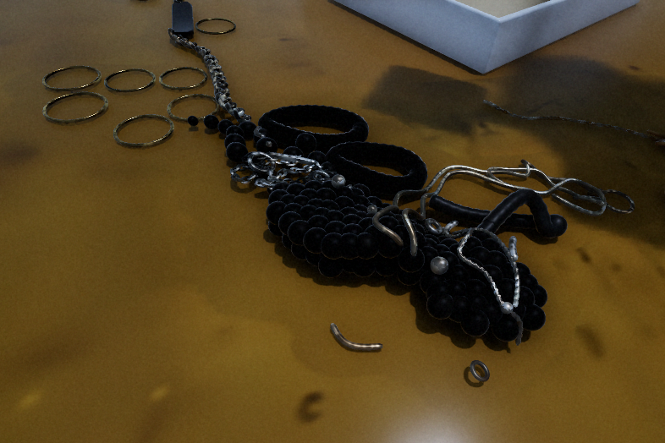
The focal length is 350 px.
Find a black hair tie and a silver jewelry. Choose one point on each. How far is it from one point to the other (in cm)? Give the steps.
Black hair tie: at (412, 165), depth: about 11.9 cm
Silver jewelry: at (478, 172), depth: about 12.5 cm
Difference in the image plane: about 2.4 cm
Depth difference = 12.5 - 11.9 = 0.6 cm
Straight-line distance = sqrt(difference in the image plane^2 + depth difference^2) = sqrt(2.4^2 + 0.6^2) = 2.5 cm
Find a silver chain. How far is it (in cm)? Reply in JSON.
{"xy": [178, 24], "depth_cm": 18.0}
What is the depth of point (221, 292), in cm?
8.9
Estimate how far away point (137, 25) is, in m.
0.180
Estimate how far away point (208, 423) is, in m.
0.071
